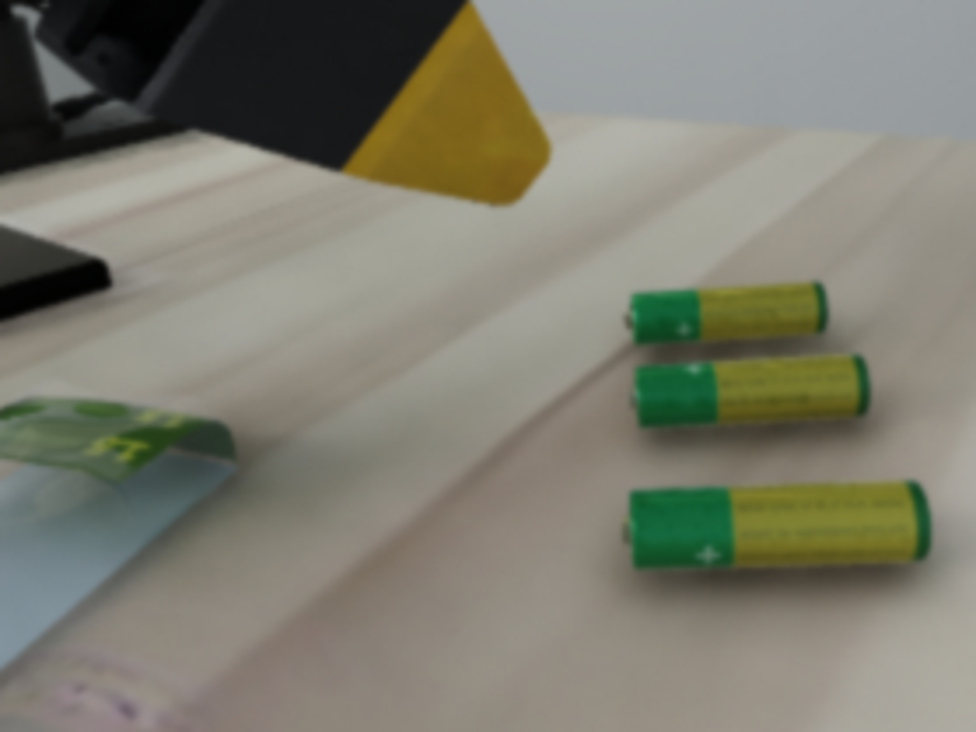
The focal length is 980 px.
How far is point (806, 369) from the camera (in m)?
0.204
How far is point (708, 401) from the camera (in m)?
0.203
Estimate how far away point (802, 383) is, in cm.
20.3
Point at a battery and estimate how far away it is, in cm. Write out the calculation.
Pixel: (655, 313)
Edge pixels: (626, 320), (828, 306)
Size in pixels = √((828 − 626)² + (320 − 306)²) = 202 px
Real size ≈ 5.0 cm
Distance = focal length × real size / size in pixels = 980 × 5.0 / 202 = 24.3 cm
